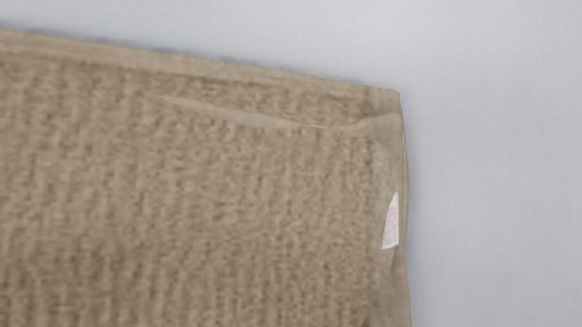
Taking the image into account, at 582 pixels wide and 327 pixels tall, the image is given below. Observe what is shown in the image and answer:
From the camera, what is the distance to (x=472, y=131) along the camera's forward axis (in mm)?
256

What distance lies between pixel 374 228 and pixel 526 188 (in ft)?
0.34

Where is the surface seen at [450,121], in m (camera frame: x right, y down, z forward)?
(0.083, -0.021, 0.254)

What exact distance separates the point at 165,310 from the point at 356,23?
160mm

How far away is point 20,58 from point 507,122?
22.3 centimetres

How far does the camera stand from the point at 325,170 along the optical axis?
0.21 m

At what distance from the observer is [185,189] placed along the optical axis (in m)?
0.19

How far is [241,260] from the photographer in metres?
0.19

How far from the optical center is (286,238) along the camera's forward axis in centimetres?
19.8

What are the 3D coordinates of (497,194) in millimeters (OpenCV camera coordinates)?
(108, 16, 251)

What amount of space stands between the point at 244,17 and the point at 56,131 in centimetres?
9.7

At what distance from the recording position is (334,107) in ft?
0.72

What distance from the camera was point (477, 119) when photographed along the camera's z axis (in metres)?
0.26

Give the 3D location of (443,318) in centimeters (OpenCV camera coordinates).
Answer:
(7.4, 7.4, 23.0)

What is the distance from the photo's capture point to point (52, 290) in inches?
6.87

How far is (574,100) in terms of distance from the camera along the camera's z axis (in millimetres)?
277
